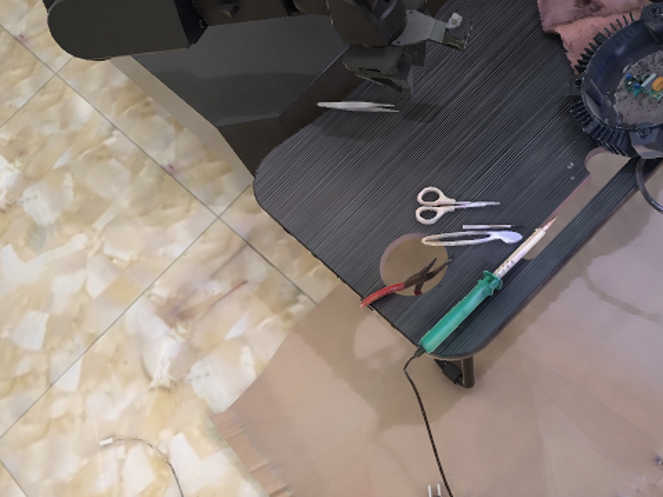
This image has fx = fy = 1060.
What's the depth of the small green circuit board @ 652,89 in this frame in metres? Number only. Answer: 1.17
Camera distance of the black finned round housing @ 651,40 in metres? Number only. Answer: 1.21
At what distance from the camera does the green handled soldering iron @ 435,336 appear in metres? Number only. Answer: 1.12
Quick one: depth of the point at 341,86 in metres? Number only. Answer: 1.43
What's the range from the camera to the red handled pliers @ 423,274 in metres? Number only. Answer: 1.19
